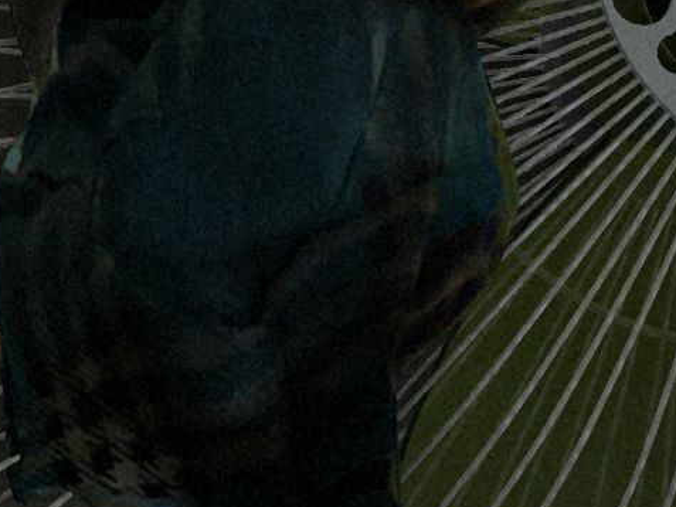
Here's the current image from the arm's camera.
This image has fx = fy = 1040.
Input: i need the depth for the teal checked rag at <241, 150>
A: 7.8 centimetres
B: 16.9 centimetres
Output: B
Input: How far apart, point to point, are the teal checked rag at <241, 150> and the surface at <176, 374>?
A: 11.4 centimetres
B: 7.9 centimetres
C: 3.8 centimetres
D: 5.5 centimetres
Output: C
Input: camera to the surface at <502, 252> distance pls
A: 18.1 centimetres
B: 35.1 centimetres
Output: A
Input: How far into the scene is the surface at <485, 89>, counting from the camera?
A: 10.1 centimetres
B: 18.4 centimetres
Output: B
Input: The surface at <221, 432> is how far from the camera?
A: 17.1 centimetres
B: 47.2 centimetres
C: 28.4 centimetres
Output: A
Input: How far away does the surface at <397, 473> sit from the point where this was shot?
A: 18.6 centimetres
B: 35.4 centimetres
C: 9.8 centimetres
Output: A
